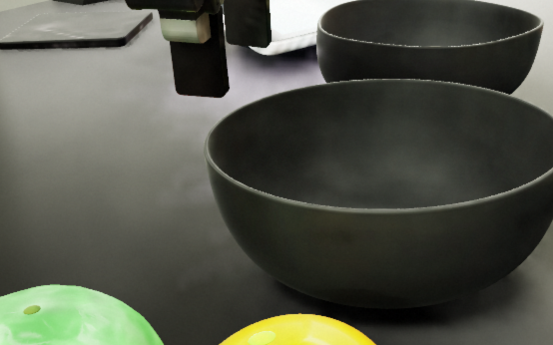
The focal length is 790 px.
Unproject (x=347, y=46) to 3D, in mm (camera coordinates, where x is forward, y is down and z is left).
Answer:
(534, -86, -48)

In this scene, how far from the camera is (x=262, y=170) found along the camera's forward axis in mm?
417

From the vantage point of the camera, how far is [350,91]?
1.450 feet

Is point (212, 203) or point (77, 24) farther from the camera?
point (77, 24)

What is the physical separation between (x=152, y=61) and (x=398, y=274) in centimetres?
51.4

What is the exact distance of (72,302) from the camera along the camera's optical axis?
0.234 meters

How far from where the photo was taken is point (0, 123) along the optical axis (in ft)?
2.042

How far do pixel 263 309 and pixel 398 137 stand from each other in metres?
0.141

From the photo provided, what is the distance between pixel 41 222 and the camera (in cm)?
45.4

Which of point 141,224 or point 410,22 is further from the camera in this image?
point 410,22

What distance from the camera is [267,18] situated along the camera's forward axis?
37.0 cm

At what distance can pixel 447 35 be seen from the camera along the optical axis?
65.7cm

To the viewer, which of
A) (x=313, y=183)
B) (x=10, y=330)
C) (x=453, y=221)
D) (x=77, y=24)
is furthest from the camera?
(x=77, y=24)

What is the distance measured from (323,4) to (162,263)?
407mm

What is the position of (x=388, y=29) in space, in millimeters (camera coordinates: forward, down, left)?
(659, -120, -94)

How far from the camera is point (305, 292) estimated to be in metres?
0.333

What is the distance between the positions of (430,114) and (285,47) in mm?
256
